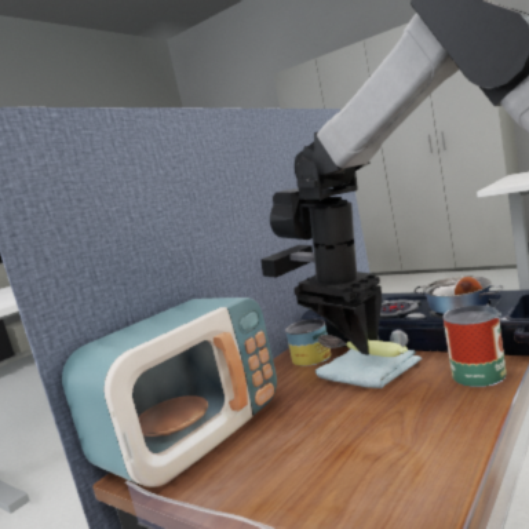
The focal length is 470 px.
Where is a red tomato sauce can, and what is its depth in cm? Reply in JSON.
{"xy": [466, 354], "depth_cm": 56.9}
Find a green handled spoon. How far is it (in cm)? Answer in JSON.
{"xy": [382, 349], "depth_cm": 62.9}
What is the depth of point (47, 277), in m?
0.52
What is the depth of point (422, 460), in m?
0.46
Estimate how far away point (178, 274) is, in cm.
66.2
